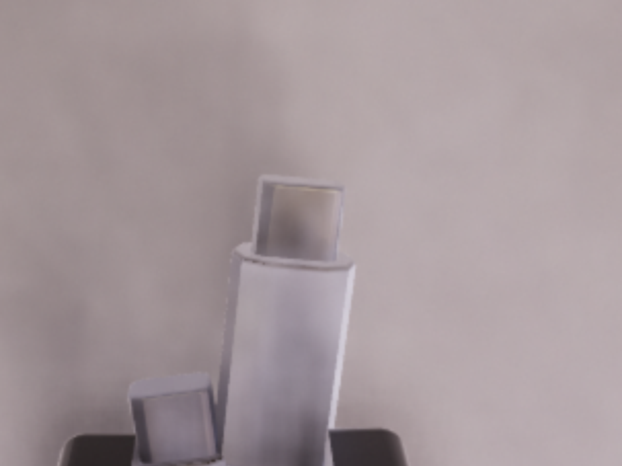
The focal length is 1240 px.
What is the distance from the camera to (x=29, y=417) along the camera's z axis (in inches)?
4.79

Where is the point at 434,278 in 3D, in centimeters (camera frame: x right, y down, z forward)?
(1.2, 0.4, 12.0)

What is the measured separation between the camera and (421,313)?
121 millimetres

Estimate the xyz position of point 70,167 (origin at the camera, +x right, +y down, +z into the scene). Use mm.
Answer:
(-22, -6, 115)

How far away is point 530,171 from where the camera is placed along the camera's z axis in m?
0.118

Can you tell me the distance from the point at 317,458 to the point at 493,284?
0.024m

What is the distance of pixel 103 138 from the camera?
0.114 meters

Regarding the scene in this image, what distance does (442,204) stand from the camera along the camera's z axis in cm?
11.8

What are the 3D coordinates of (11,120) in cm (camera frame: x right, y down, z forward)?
(-2.8, -1.0, 11.3)

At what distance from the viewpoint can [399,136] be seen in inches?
4.58

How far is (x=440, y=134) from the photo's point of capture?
117mm

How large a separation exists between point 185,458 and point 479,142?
4.1 cm

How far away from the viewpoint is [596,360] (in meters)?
0.124

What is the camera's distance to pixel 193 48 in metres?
0.113
